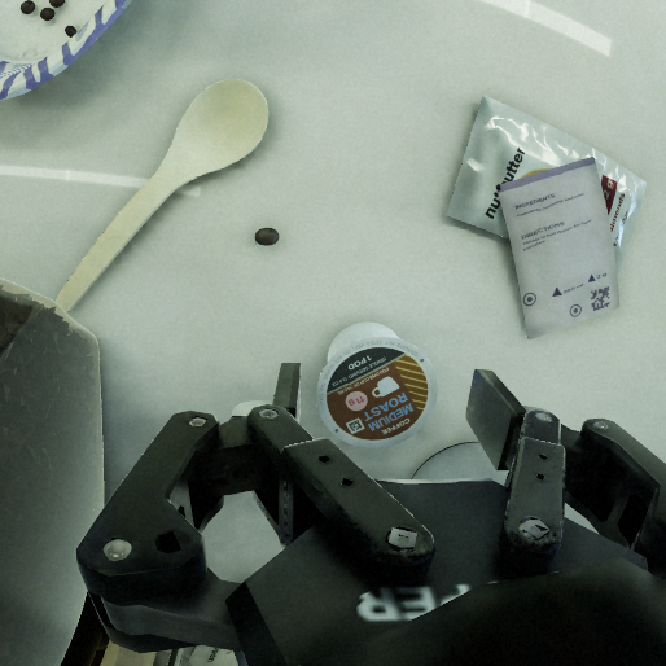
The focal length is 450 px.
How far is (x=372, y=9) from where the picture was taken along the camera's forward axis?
175 millimetres

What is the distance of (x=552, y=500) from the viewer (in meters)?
0.080

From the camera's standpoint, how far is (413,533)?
2.84 inches

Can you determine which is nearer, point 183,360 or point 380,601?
point 380,601

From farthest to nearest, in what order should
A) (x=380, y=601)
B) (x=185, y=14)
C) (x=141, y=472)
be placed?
(x=185, y=14) > (x=141, y=472) > (x=380, y=601)

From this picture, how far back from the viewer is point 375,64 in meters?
0.184

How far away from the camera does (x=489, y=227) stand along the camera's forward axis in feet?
0.667

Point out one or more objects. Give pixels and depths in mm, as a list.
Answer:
- packets [543,147]: 192 mm
- cream utensil [229,134]: 189 mm
- coffee pod [368,389]: 181 mm

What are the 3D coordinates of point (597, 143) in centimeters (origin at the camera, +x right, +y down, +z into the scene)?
(13.9, -10.0, 19.7)

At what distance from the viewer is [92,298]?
21.0 cm

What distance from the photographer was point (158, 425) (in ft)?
0.763

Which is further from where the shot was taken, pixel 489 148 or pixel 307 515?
pixel 489 148

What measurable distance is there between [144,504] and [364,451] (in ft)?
0.574

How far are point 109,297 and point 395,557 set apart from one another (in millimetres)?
197

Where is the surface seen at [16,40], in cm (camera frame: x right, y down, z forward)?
(-16.6, -15.6, 16.4)

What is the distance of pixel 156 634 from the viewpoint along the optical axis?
0.220ft

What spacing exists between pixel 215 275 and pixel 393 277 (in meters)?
0.084

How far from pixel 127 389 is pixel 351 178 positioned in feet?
0.518
